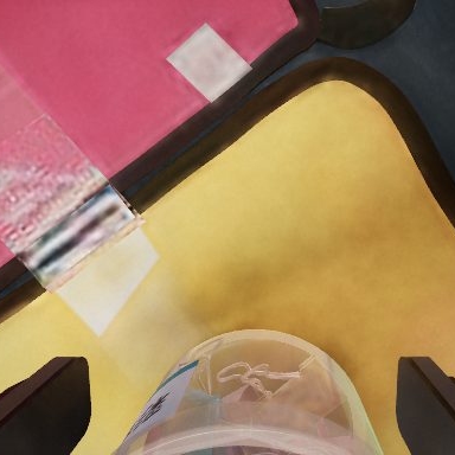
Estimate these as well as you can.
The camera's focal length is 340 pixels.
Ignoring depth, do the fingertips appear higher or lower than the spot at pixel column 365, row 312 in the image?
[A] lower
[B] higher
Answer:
A
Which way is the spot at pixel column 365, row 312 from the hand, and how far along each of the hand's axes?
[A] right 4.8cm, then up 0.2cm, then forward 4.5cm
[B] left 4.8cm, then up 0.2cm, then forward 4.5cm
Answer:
A
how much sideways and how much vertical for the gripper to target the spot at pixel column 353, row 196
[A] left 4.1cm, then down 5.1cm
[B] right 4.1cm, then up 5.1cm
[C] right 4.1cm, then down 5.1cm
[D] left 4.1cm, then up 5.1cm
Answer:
B
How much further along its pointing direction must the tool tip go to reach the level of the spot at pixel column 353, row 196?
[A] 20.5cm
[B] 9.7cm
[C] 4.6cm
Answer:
C
